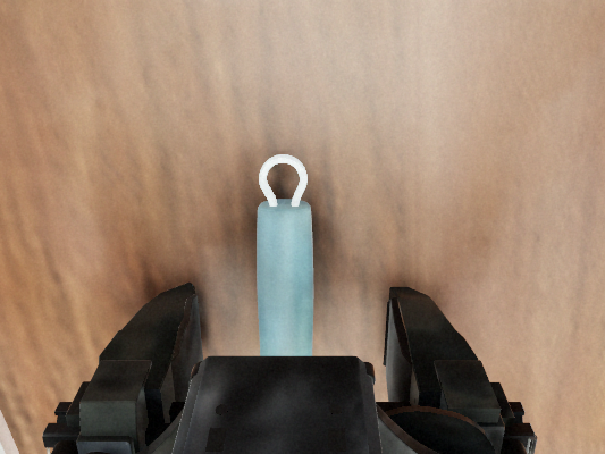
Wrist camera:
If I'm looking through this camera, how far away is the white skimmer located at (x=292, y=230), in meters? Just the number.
0.144
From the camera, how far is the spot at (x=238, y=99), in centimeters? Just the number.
14.1
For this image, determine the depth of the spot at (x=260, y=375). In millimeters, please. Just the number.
93
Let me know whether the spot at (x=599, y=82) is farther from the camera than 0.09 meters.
Yes
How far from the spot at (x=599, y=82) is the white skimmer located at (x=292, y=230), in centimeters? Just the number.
7.6
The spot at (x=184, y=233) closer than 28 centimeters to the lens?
Yes
